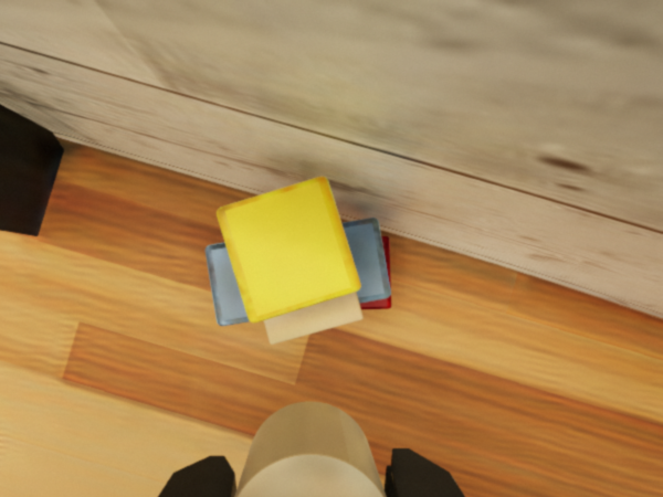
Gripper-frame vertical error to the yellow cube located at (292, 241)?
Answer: 0.038 metres up
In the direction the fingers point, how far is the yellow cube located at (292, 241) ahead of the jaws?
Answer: About 0.038 metres
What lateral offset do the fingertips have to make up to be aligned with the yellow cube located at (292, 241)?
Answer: 0.004 metres left
